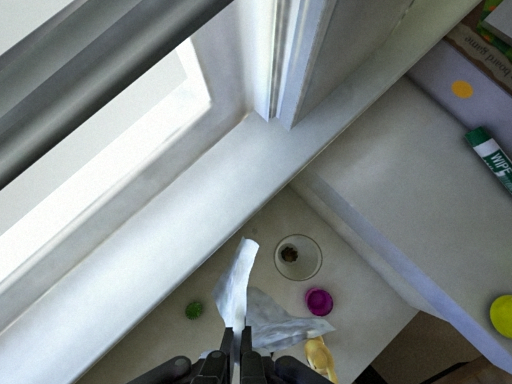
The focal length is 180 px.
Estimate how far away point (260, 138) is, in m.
0.205
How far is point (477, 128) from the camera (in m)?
0.253
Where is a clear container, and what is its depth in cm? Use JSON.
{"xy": [295, 269], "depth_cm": 42.4}
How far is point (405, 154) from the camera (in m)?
0.272
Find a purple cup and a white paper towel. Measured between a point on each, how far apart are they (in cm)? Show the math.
Purple cup: at (319, 307), depth ≈ 44.3 cm
White paper towel: at (235, 299), depth ≈ 16.6 cm
Gap in the image plane ≈ 22.8 cm
Depth gap = 44.3 − 16.6 = 27.7 cm
Straight-line distance = √(gap in the image plane² + depth gap²) = √(22.8² + 27.7²) = 35.9 cm
